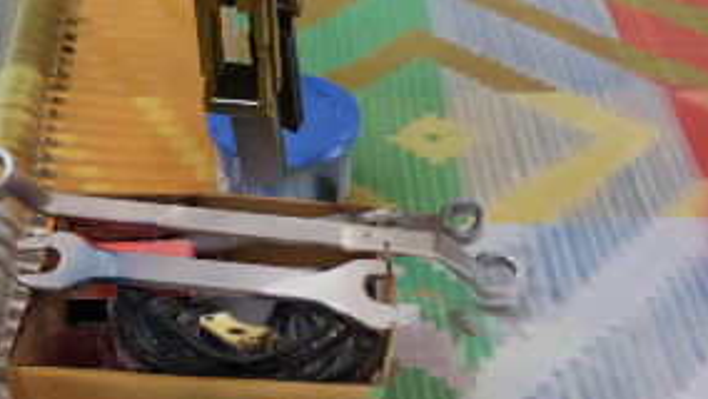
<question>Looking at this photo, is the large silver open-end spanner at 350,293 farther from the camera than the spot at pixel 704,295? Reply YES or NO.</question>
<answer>NO</answer>
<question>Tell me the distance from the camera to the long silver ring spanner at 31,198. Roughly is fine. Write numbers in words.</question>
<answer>eighty-one centimetres</answer>
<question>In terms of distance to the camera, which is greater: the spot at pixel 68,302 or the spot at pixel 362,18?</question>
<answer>the spot at pixel 362,18</answer>
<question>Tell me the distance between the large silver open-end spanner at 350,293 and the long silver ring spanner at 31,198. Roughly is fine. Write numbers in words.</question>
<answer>nineteen centimetres</answer>
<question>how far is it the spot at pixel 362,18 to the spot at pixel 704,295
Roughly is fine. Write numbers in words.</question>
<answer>forty centimetres</answer>
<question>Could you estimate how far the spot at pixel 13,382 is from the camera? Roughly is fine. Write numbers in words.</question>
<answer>seventy-one centimetres</answer>
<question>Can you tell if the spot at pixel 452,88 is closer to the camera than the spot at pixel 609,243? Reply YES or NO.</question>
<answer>NO</answer>
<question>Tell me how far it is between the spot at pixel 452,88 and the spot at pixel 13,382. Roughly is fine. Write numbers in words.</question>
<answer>forty-eight centimetres</answer>
